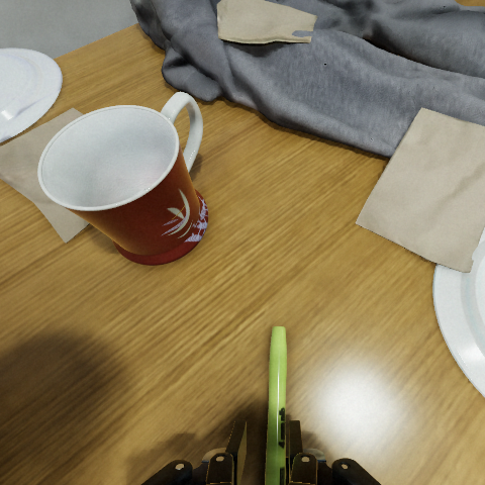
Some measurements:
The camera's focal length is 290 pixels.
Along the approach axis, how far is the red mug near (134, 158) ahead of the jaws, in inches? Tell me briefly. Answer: Approx. 1.7 inches.
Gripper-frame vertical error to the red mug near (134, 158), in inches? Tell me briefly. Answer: That's 8.0 inches up, gripper frame.
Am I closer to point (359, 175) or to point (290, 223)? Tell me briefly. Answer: The nearer one: point (290, 223).
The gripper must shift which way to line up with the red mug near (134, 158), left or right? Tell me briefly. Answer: Left!
